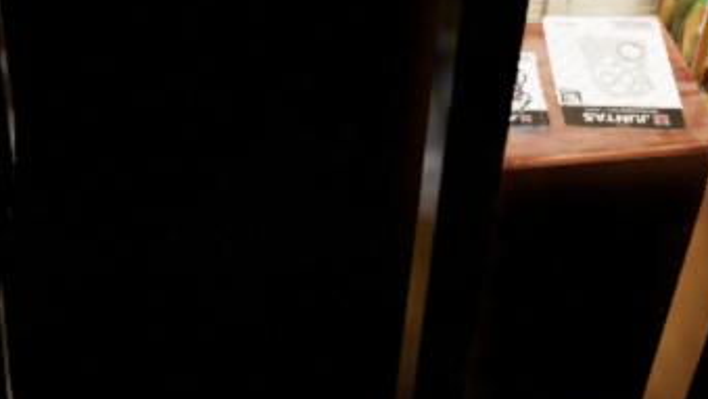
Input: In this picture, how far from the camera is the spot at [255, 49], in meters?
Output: 2.36
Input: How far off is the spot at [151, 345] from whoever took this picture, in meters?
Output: 2.80
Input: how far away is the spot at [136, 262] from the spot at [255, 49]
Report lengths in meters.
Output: 0.50
